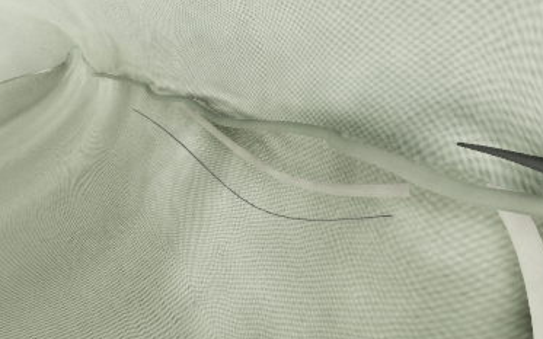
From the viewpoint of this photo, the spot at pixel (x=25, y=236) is 229 mm away.
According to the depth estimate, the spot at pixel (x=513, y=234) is 63 mm from the camera.
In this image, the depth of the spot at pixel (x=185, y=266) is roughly 146 mm.
